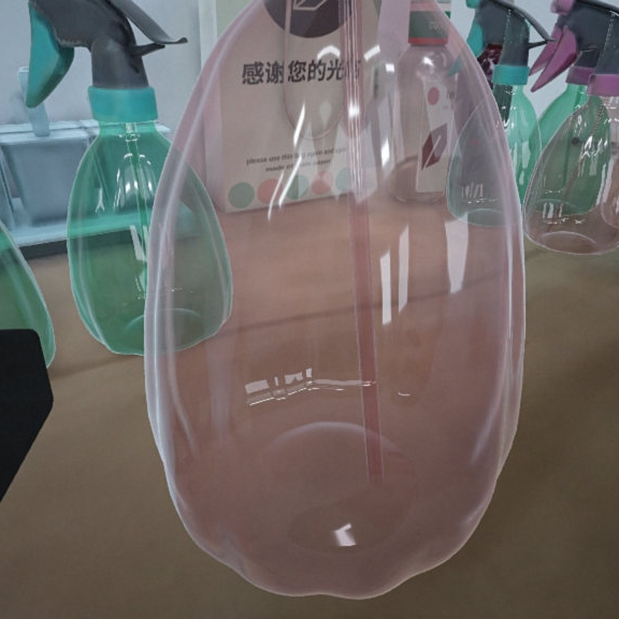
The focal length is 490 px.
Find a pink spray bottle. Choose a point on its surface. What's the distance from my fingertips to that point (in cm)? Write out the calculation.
Where the fingertips would meet: pixel (344, 367), depth ≈ 8.2 cm
Pink spray bottle: pixel (322, 441), depth ≈ 8.1 cm
Forward = object depth - fingertip depth = 8.1 - 8.2 = -0.1 cm
Right of the fingertips ≈ -0.4 cm
Down from the fingertips ≈ 1.2 cm
Distance = √(forward² + right² + down²) = √((-0.1)² + (-0.4)² + 1.2²) = 1.3 cm
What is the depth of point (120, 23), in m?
0.23
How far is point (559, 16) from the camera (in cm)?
47.1
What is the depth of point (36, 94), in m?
0.26
